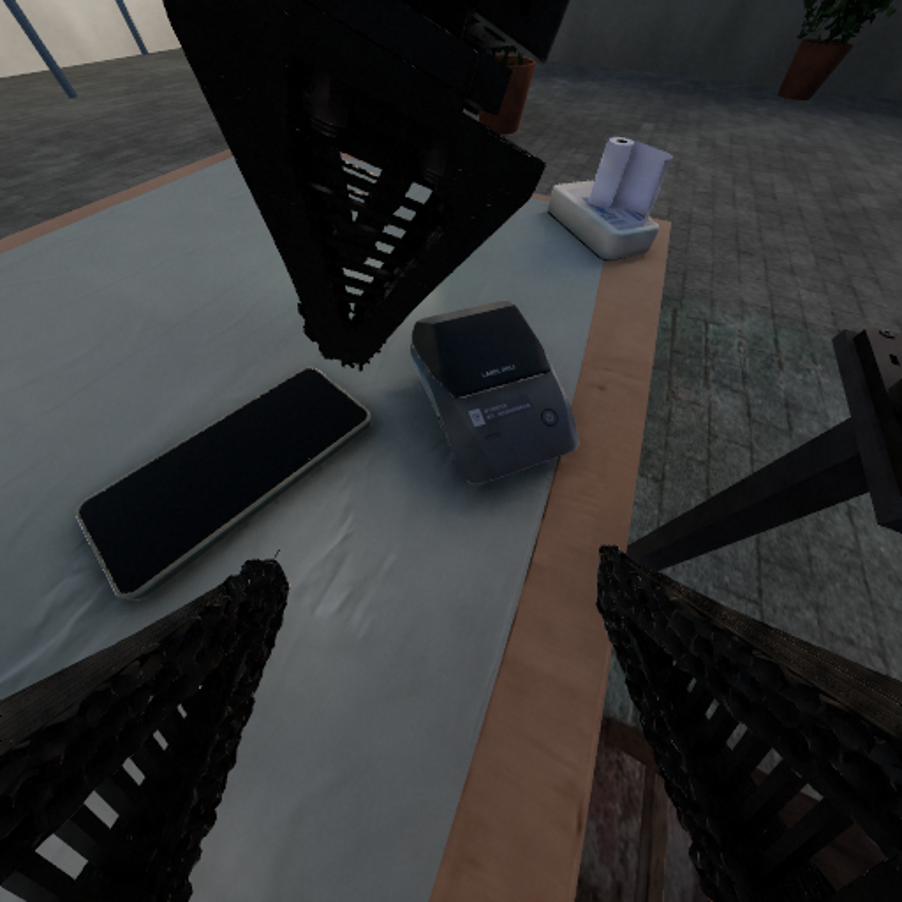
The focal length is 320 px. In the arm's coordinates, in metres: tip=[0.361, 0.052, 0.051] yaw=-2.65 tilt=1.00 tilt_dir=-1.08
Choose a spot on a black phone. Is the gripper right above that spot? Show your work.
Black phone: pixel (259, 437)
Spot straight below the gripper: (443, 608)
Error right in the image ≈ -0.123 m
Error up in the image ≈ 0.110 m
Image right, in the arm's axes = (cos(yaw), sin(yaw)) = (cos(-2.65), sin(-2.65)) = (-0.882, -0.472)
Image up, in the arm's axes = (-sin(yaw), cos(yaw)) = (0.472, -0.882)
Move = error right × image right + error up × image up = -0.123 × (-0.882, -0.472) + 0.110 × (0.472, -0.882) = (0.160, -0.039) m
Goal = tip + move = (0.361, 0.052) + (0.160, -0.039) = (0.521, 0.013) m
Length of the move = √(0.160² + (-0.039)²) = 0.165 m
Lined up (within 0.02 m)? 0.165 ≥ 0.02, so no
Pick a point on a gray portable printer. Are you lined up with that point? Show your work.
Gray portable printer: pixel (490, 407)
Spot straight below the gripper: (443, 608)
Error right in the image ≈ 0.033 m
Error up in the image ≈ 0.107 m
Image right, in the arm's axes = (cos(yaw), sin(yaw)) = (cos(-2.65), sin(-2.65)) = (-0.882, -0.472)
Image up, in the arm's axes = (-sin(yaw), cos(yaw)) = (0.472, -0.882)
Move = error right × image right + error up × image up = 0.033 × (-0.882, -0.472) + 0.107 × (0.472, -0.882) = (0.021, -0.110) m
Goal = tip + move = (0.361, 0.052) + (0.021, -0.110) = (0.382, -0.058) m
Length of the move = √(0.021² + (-0.110)²) = 0.112 m
Lined up (within 0.02 m)? 0.112 ≥ 0.02, so no
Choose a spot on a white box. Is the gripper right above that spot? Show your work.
White box: pixel (624, 235)
Spot straight below the gripper: (443, 608)
Error right in the image ≈ 0.212 m
Error up in the image ≈ 0.363 m
Image right, in the arm's axes = (cos(yaw), sin(yaw)) = (cos(-2.65), sin(-2.65)) = (-0.882, -0.472)
Image up, in the arm's axes = (-sin(yaw), cos(yaw)) = (0.472, -0.882)
Move = error right × image right + error up × image up = 0.212 × (-0.882, -0.472) + 0.363 × (0.472, -0.882) = (-0.016, -0.420) m
Goal = tip + move = (0.361, 0.052) + (-0.016, -0.420) = (0.345, -0.368) m
Length of the move = √((-0.016)² + (-0.420)²) = 0.420 m
Lined up (within 0.02 m)? 0.420 ≥ 0.02, so no
